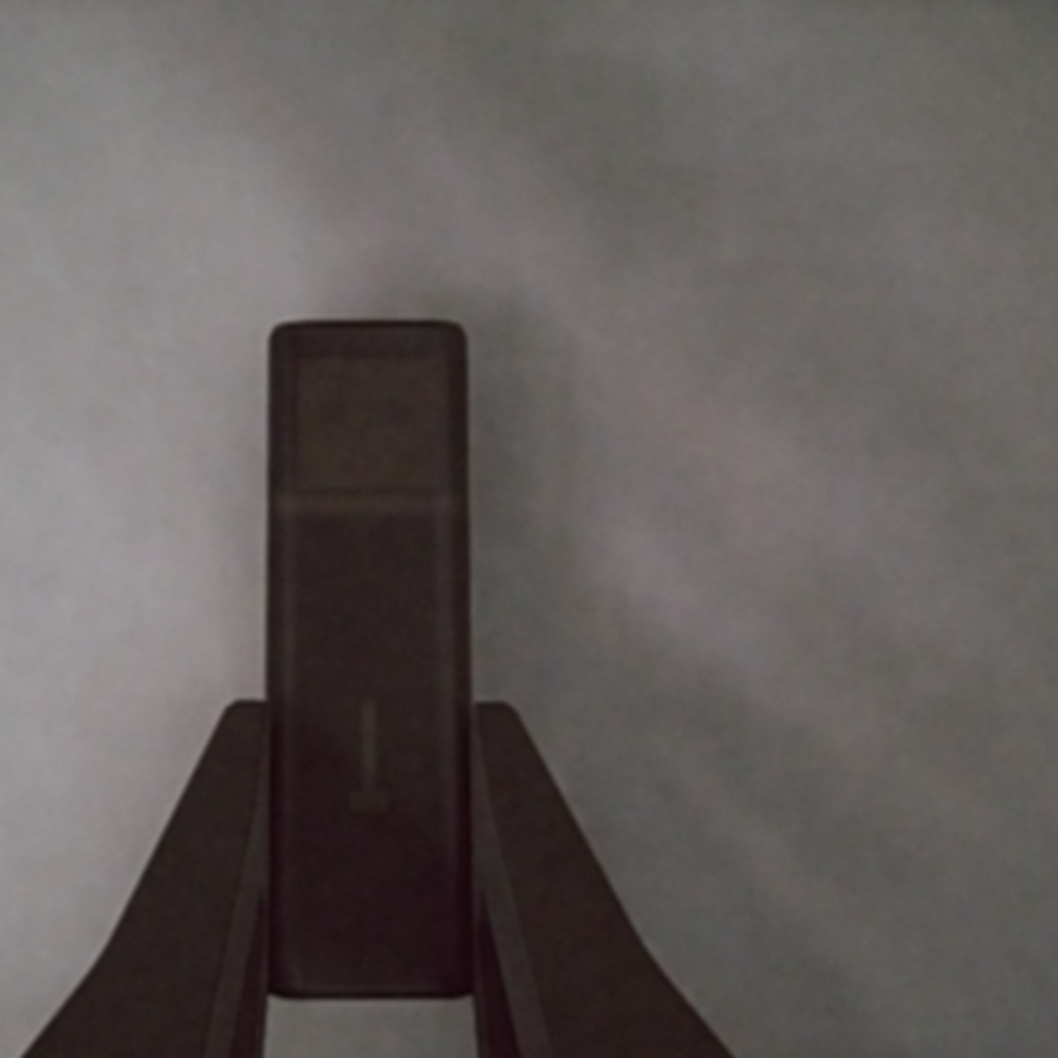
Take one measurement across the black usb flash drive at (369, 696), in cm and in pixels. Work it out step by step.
Actual size ≈ 5.8 cm
Opposite edges: (369, 320), (369, 1002)
Size in pixels = 1002 − 320 = 682 px
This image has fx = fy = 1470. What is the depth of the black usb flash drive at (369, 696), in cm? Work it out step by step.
Depth = focal length × actual size ÷ size in pixels = 1470 × 5.8 ÷ 682 = 12.5 cm
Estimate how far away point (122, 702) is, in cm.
16.8
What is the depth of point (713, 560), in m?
0.169
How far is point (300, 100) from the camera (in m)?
0.174
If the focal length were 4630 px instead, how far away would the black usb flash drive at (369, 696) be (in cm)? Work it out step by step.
Depth = focal length × actual size ÷ size in pixels = 4630 × 5.8 ÷ 682 = 39.4 cm
